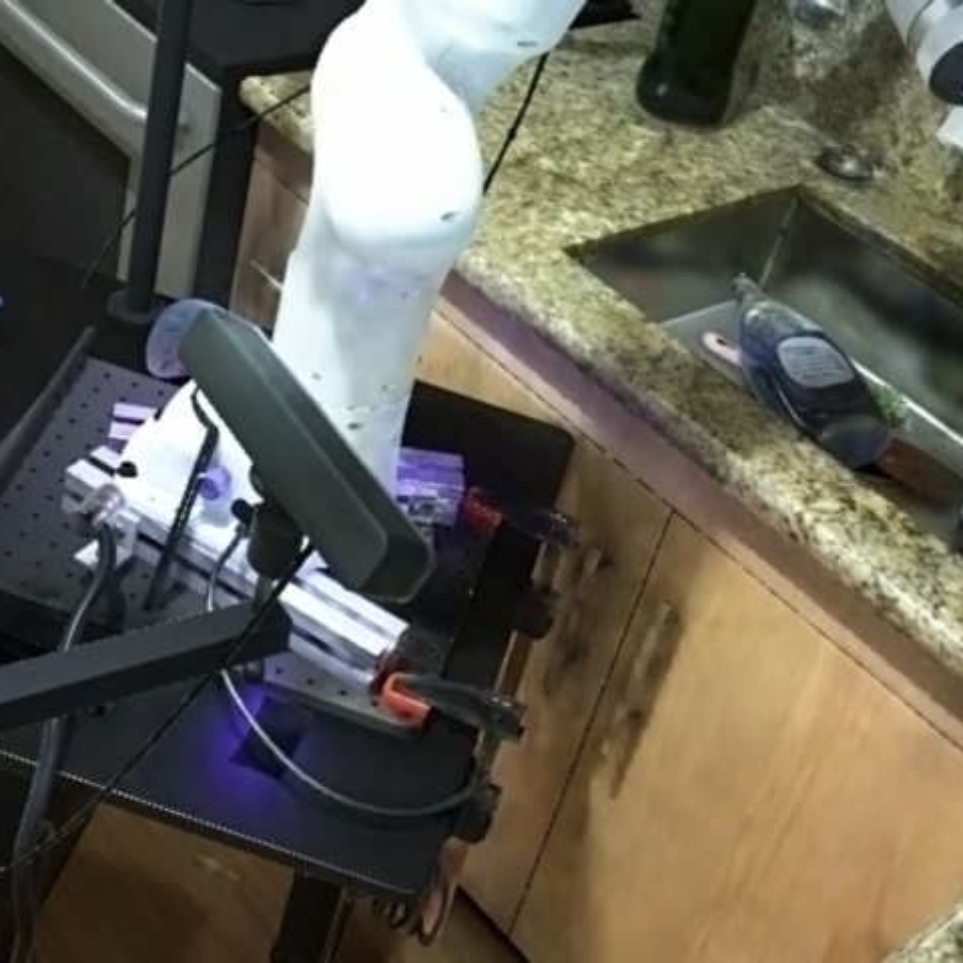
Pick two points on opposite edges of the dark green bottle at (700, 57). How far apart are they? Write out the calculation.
Physical size ≈ 9.7 cm
Endpoints: (652, 44), (735, 67)
Size in pixels = √((735 − 652)² + (67 − 44)²) = 86 px
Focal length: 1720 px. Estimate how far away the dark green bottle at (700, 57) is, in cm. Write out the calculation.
Distance = focal length × physical size / size in pixels = 1720 × 9.7 / 86 = 194.0 cm
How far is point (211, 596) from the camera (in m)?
1.234
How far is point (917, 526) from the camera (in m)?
1.445
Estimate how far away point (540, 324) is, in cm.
158.5
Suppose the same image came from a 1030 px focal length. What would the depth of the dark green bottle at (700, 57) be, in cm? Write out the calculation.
Distance = focal length × physical size / size in pixels = 1030 × 9.7 / 86 = 116.2 cm
